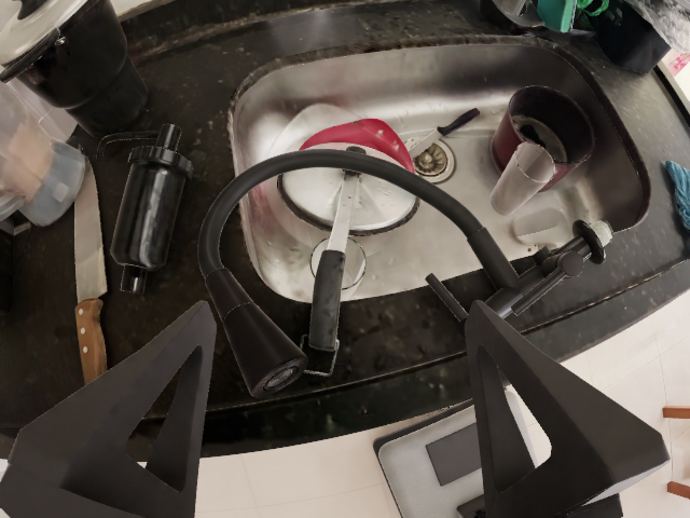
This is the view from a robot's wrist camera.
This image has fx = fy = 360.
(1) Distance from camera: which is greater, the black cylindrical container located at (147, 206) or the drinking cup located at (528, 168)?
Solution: The drinking cup.
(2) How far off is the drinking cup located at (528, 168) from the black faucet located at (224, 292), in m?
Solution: About 0.441 m.
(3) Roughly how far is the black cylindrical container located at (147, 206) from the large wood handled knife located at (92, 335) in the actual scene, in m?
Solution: About 0.146 m.
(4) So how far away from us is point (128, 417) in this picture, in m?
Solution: About 0.064 m.
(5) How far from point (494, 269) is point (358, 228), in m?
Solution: About 0.167 m.
